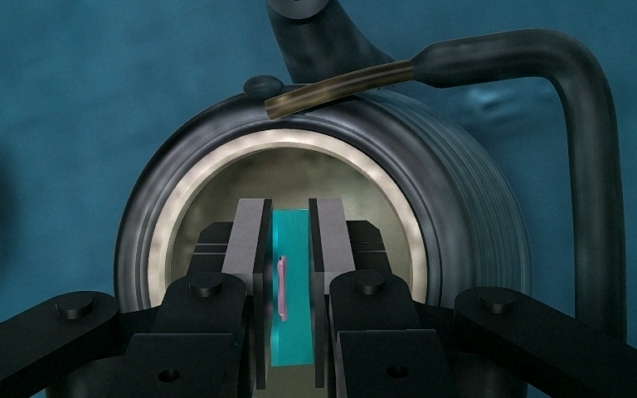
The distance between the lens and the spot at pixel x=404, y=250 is 20 cm.
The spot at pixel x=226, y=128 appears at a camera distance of 16 cm.
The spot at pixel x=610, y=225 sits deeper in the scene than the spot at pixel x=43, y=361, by 4 cm.
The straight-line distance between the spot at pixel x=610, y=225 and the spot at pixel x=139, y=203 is 10 cm.
